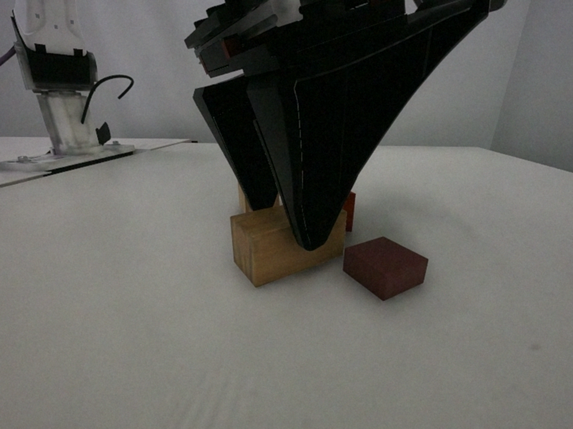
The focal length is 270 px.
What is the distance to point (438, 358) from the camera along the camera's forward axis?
3.79 inches

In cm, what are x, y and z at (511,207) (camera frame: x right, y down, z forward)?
(20.2, -0.6, 24.0)

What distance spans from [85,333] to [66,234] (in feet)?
0.390

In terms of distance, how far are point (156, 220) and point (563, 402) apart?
23.8cm

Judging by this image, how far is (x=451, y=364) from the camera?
0.309ft

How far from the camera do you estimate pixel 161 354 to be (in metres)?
0.098

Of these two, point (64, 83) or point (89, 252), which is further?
point (64, 83)

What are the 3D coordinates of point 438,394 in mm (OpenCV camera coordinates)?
(48, 57, 84)

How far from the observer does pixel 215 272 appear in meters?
0.147

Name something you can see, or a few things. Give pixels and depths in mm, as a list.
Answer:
- small dark red block (380, 271): 121 mm

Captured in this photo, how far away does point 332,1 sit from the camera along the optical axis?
0.113 metres

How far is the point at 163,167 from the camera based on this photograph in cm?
40.1

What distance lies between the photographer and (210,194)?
0.280 m

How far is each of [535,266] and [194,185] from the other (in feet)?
0.993

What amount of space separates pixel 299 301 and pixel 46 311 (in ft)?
0.371

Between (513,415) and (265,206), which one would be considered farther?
(265,206)

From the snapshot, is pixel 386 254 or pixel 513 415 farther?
pixel 386 254

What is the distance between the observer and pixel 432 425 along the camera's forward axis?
7.6cm
